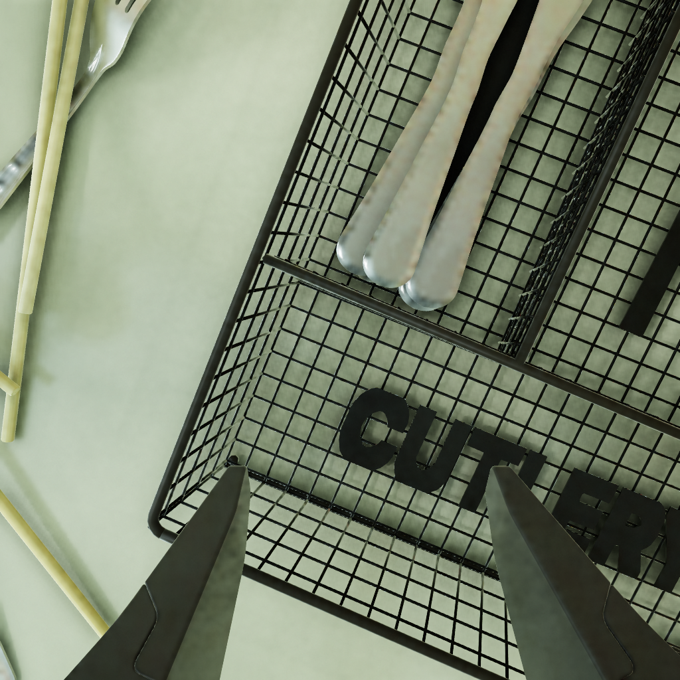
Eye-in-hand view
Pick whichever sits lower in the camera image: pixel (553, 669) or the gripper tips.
Pixel (553, 669) is lower in the camera image.
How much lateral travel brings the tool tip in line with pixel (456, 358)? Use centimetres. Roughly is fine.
Something like 4 cm to the right.
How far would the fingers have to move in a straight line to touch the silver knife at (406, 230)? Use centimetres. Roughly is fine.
That's about 10 cm.
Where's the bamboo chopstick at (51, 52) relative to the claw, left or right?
It's left for the bamboo chopstick at (51, 52).
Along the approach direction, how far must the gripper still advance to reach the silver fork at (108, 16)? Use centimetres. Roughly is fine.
Roughly 15 cm.
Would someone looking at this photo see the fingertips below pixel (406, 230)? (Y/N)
Y.
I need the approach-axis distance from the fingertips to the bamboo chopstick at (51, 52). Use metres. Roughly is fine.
Still 0.14 m.
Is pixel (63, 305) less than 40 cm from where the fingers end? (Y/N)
Y.
